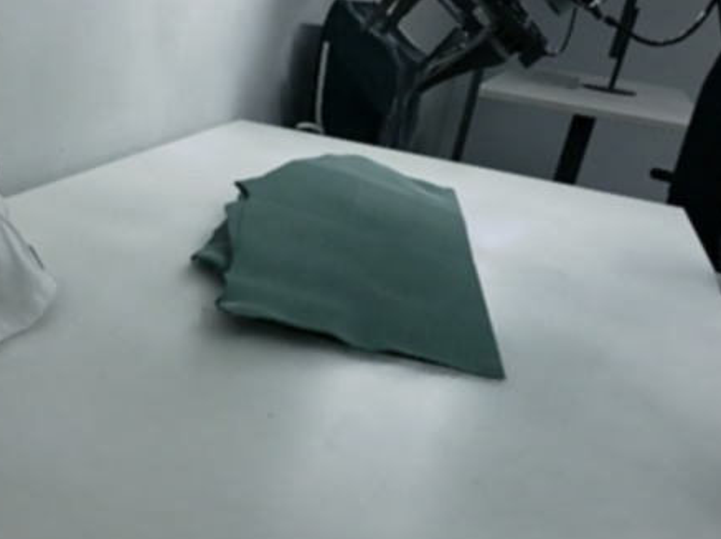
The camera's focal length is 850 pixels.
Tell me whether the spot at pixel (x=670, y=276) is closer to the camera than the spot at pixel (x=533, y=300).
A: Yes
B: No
B: No
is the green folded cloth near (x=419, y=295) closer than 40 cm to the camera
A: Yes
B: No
B: No
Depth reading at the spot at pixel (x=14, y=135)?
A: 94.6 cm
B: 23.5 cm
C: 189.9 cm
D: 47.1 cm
A: 94.6 cm
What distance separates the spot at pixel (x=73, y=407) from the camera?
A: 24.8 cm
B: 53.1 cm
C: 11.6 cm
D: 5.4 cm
B: 53.1 cm
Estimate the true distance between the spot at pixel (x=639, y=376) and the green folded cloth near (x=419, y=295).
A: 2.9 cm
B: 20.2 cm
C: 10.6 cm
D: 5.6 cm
B: 20.2 cm
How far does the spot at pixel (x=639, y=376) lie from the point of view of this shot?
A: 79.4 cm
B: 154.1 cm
A: 79.4 cm
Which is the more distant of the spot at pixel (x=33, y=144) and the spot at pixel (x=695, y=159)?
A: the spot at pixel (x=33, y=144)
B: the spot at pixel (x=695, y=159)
B: the spot at pixel (x=695, y=159)
